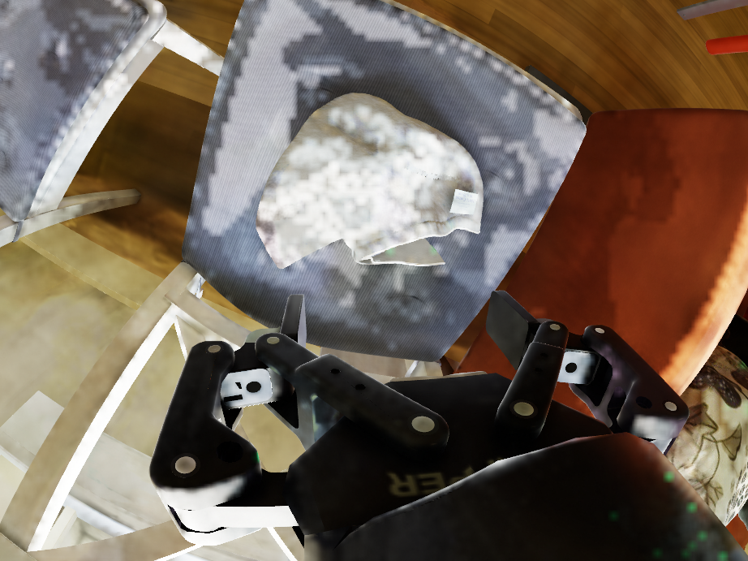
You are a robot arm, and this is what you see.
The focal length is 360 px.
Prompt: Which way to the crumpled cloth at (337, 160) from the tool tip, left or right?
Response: left

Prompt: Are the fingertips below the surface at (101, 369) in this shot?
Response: no

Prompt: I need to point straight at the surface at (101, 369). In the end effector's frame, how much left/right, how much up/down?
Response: 22.6 cm to the left, 9.1 cm down

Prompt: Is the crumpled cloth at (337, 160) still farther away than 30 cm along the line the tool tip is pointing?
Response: no

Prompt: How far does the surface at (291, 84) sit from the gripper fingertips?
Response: 28.4 cm

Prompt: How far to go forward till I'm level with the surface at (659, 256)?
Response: 13.2 cm

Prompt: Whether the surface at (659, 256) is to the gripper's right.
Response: yes

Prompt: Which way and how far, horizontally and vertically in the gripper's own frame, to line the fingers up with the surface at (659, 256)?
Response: 36.9 cm to the right, 2.6 cm down

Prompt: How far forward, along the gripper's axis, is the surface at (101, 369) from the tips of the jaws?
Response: 5.7 cm

